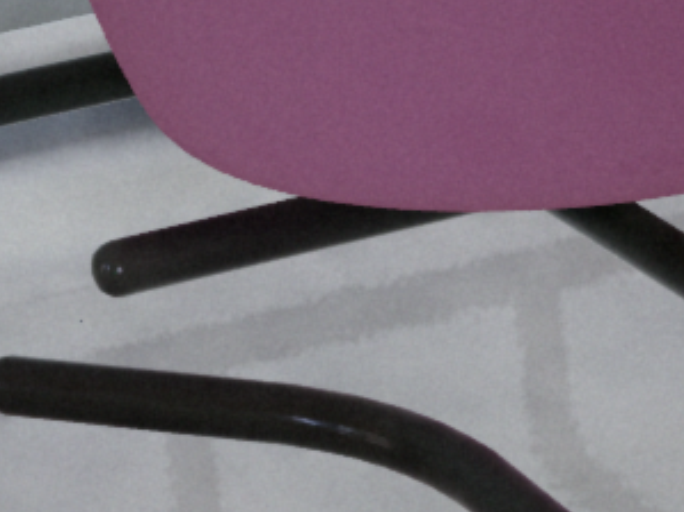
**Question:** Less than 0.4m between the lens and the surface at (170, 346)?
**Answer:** nope

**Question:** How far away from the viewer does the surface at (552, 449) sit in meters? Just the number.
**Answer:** 0.722

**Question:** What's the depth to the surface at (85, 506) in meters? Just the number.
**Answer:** 0.709

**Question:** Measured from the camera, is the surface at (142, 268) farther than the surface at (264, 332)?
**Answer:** nope

